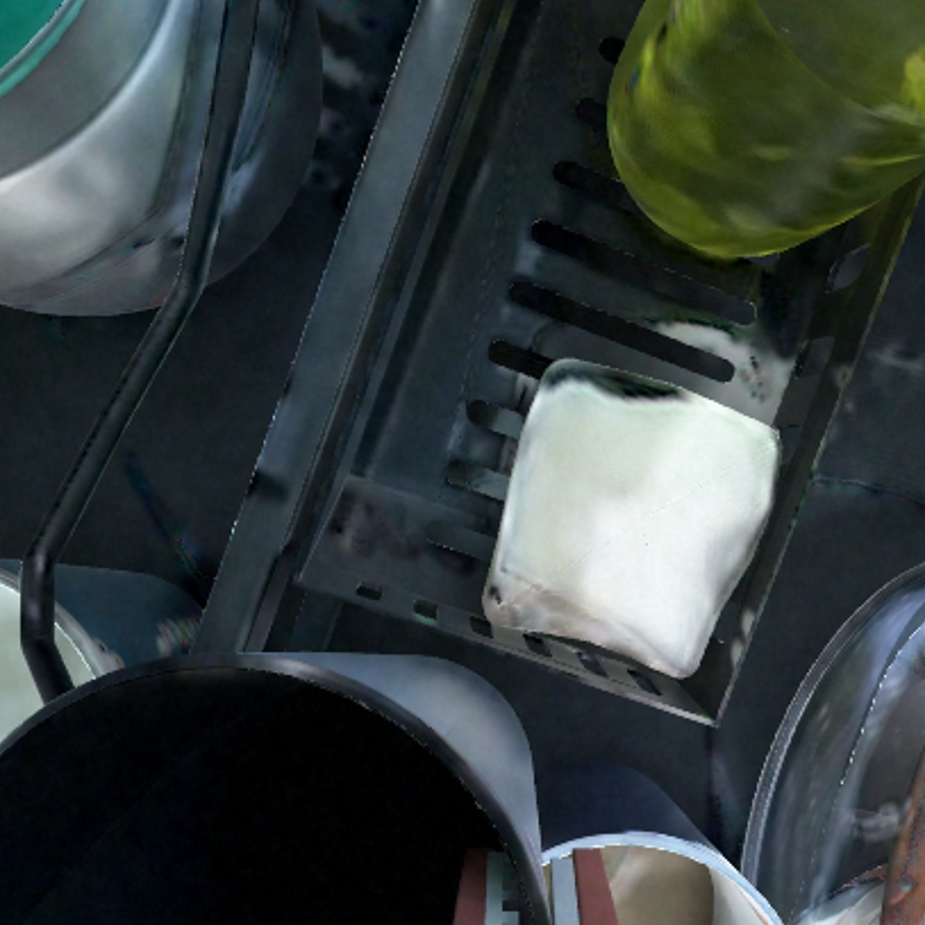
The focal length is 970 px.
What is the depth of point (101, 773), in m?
0.148
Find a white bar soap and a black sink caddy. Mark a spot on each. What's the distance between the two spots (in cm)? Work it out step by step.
White bar soap: pixel (614, 521), depth ~ 21.1 cm
Black sink caddy: pixel (398, 430), depth ~ 22.0 cm
Difference across the image ~ 5.2 cm
Depth difference = 22.0 - 21.1 = 0.9 cm
Total distance = sqrt(difference across the image**2 + depth difference**2) = sqrt(5.2**2 + 0.9**2) = 5.3 cm
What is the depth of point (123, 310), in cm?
28.6
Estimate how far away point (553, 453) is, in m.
0.208
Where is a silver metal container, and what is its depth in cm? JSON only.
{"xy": [126, 103], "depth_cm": 20.5}
